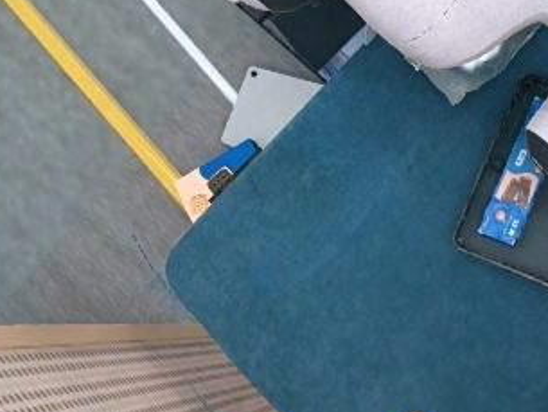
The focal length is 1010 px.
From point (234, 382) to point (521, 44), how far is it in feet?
2.912

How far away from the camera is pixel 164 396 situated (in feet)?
5.238

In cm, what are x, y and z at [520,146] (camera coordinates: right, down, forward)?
(35.0, -8.4, 144.4)

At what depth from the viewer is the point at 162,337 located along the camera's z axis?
5.979ft

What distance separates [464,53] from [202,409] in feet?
2.976

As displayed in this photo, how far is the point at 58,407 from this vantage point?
125.6 centimetres

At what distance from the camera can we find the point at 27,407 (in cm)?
118.9

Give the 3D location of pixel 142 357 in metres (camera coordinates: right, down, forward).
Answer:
(-0.217, 0.249, 1.670)

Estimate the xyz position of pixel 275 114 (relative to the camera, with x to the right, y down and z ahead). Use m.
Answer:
(0.004, -0.212, 2.345)

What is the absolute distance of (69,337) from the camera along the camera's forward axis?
1457 mm

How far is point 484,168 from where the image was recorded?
4.814 ft

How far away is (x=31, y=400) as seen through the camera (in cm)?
121.2

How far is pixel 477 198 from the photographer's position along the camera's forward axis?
58.91 inches

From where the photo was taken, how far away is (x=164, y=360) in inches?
68.73
